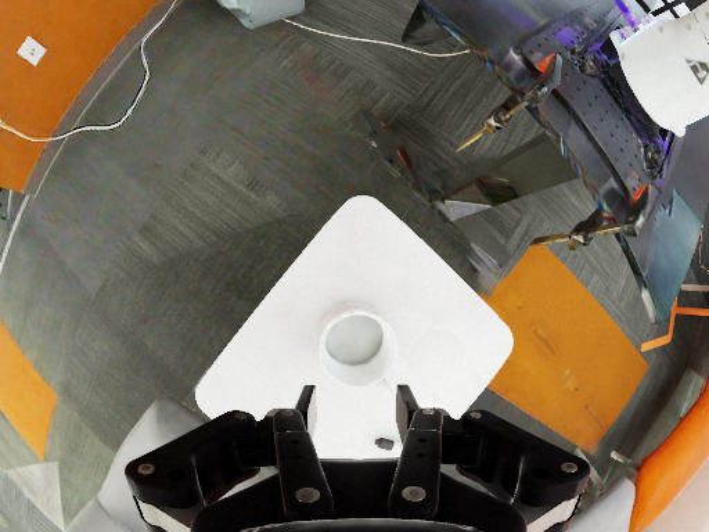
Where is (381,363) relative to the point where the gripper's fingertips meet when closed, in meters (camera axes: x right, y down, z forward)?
(0.032, 0.050, 0.225)

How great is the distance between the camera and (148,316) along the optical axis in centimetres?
101.9

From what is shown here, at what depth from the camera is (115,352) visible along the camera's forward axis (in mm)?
1003

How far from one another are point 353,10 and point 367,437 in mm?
1509

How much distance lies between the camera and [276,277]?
1.06m

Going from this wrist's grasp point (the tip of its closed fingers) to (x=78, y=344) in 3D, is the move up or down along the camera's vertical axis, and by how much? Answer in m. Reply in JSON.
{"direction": "down", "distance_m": 0.260}

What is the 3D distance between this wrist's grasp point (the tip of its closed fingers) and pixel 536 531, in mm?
116

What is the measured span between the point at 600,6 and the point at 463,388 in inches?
29.09

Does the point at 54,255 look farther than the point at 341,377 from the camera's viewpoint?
Yes

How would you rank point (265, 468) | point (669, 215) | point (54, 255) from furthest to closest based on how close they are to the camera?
1. point (54, 255)
2. point (265, 468)
3. point (669, 215)

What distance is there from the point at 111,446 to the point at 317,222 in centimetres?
136.6

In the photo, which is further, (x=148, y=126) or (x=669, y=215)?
(x=148, y=126)

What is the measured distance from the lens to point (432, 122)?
3.656 feet

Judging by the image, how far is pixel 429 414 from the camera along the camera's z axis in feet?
0.37

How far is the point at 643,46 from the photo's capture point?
0.729 ft

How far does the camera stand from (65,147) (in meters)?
0.97

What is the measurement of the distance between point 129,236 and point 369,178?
3.045ft

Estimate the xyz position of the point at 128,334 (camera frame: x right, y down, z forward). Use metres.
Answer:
(-0.874, 0.265, 1.009)

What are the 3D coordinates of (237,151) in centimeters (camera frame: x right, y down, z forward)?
(-41.8, -40.8, 104.9)

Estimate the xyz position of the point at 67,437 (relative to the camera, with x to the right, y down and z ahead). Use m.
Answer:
(-1.407, 0.838, 0.962)

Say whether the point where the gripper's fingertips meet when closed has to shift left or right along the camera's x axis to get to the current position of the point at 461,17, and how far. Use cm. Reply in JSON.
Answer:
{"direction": "right", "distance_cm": 13.5}

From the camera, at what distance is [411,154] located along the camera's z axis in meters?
1.00

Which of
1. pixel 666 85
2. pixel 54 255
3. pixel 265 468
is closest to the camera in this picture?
pixel 666 85

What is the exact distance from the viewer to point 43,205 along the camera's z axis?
95.8 centimetres

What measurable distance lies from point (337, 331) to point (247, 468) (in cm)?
33.6

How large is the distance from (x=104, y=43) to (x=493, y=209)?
5.782 feet

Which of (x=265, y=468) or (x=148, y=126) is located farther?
(x=148, y=126)
